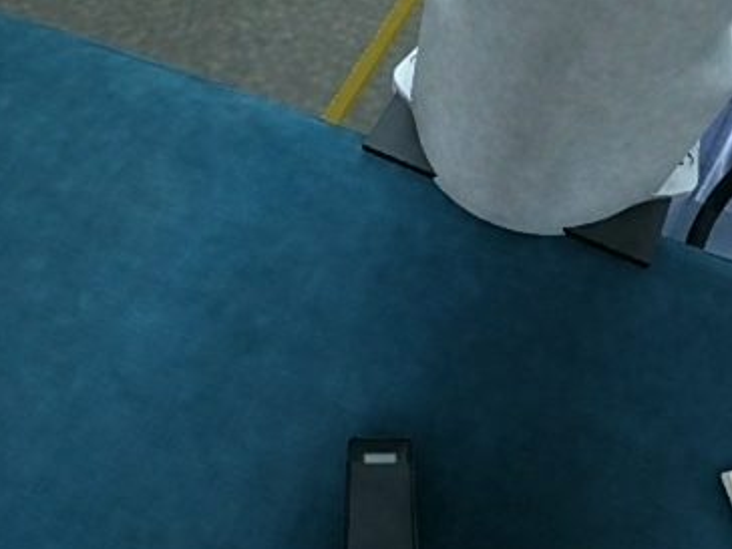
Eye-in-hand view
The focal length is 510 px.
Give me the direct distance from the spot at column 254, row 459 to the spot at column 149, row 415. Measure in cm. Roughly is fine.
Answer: 5
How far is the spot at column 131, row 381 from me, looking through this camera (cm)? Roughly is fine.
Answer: 25
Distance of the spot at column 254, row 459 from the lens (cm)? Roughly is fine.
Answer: 24
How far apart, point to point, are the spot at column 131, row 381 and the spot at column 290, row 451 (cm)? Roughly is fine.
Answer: 9
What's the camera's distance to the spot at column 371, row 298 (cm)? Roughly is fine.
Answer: 27
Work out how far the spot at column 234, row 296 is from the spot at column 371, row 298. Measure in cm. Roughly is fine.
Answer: 7
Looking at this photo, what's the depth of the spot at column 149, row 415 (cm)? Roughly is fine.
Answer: 25
